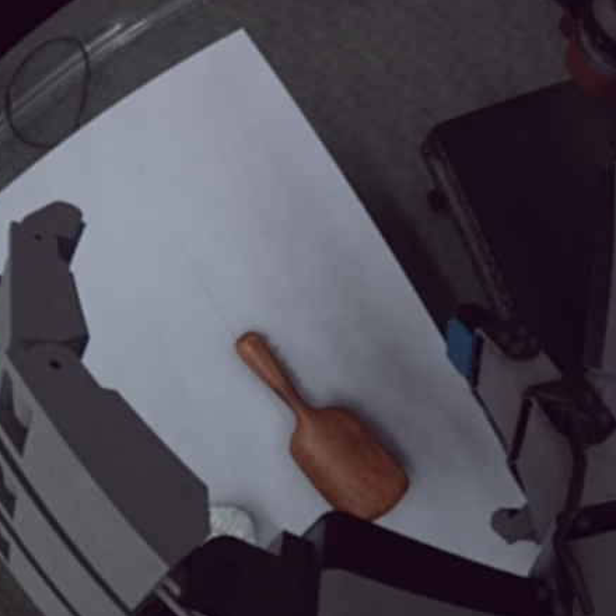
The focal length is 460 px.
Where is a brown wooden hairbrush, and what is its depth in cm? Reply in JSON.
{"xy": [353, 461], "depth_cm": 45.1}
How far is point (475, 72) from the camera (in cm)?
111.1
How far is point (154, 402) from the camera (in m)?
0.500
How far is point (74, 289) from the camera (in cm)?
12.6
